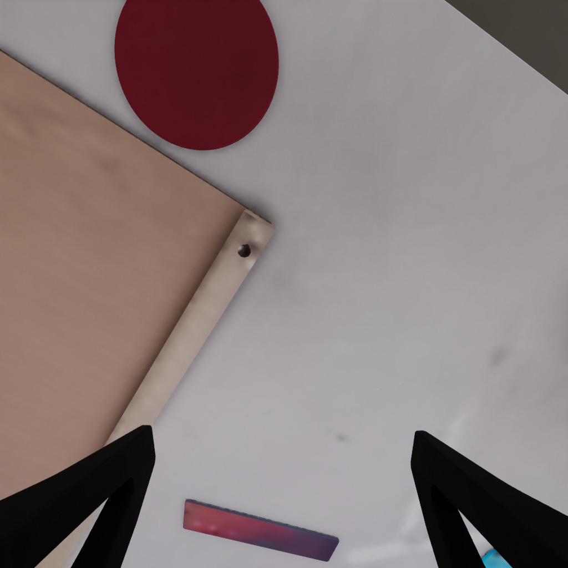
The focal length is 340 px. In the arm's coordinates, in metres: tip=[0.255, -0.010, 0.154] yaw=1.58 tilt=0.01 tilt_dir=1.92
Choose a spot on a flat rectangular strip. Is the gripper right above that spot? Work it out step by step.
Flat rectangular strip: at (229, 525)
Going straight down, the gripper lands at: (285, 303)
Error right in the image ≈ -0.045 m
Error up in the image ≈ -0.198 m
Image right, in the arm's axes = (cos(yaw), sin(yaw)) = (cos(1.58), sin(1.58)) = (-0.009, 1.000)
Image up, in the arm's axes = (-sin(yaw), cos(yaw)) = (-1.000, -0.009)
Move = error right × image right + error up × image up = -0.045 × (-0.009, 1.000) + (-0.198) × (-1.000, -0.009) = (0.198, -0.043) m
Target = tip + move = (0.255, -0.010) + (0.198, -0.043) = (0.453, -0.053) m
Length of the move = √(0.198² + (-0.043)²) = 0.203 m
Lined up (within 0.02 m)? 0.203 ≥ 0.02, so no
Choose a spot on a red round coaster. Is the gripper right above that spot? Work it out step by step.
Red round coaster: at (196, 77)
Going straight down, the gripper lands at: (285, 303)
Error right in the image ≈ -0.051 m
Error up in the image ≈ 0.133 m
Image right, in the arm's axes = (cos(yaw), sin(yaw)) = (cos(1.58), sin(1.58)) = (-0.009, 1.000)
Image up, in the arm's axes = (-sin(yaw), cos(yaw)) = (-1.000, -0.009)
Move = error right × image right + error up × image up = -0.051 × (-0.009, 1.000) + 0.133 × (-1.000, -0.009) = (-0.133, -0.052) m
Target = tip + move = (0.255, -0.010) + (-0.133, -0.052) = (0.122, -0.062) m
Length of the move = √((-0.133)² + (-0.052)²) = 0.143 m
Lined up (within 0.02 m)? 0.143 ≥ 0.02, so no
